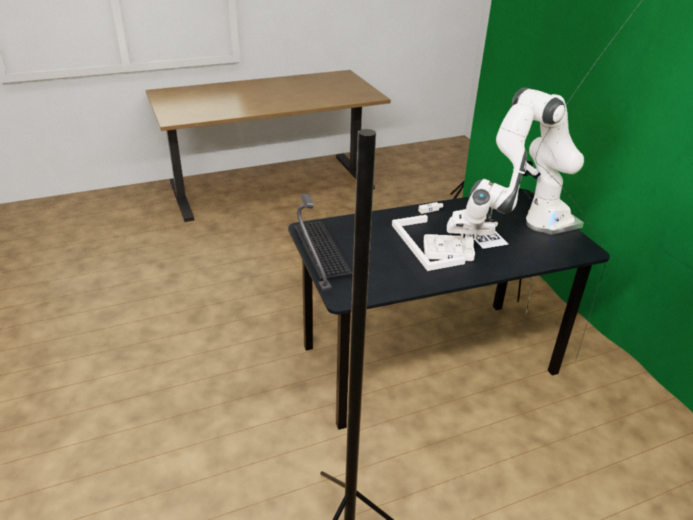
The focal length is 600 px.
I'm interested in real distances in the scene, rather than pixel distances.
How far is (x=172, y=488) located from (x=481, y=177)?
270.1cm

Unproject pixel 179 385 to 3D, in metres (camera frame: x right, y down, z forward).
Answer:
(-0.814, 0.613, 2.914)

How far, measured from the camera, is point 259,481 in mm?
2479

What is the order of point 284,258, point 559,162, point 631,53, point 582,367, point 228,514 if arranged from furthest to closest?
point 284,258 → point 582,367 → point 631,53 → point 559,162 → point 228,514

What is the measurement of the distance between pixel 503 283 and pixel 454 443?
41.49 inches

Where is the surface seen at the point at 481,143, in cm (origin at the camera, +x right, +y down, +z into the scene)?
(88.4, -76.0, 390.9)

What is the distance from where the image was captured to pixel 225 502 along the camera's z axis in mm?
2398

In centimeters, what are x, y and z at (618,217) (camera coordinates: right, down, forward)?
(137.8, -21.8, 302.8)

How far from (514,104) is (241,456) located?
1.86 meters

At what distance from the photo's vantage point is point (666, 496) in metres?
2.47

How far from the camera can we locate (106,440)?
8.641 feet

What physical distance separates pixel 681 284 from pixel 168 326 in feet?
8.49

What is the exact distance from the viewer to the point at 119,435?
8.716 ft

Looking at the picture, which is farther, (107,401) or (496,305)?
(496,305)

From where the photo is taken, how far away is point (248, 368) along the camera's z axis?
3021mm

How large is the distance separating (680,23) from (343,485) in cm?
232.9

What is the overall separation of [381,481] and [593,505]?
862 mm

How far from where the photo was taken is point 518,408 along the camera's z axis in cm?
284.3

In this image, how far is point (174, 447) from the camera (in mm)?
2609

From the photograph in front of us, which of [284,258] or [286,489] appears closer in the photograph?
[286,489]

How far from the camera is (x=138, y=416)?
2.75 m

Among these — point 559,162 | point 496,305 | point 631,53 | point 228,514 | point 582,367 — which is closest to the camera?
point 228,514

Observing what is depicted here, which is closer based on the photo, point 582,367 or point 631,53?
point 631,53
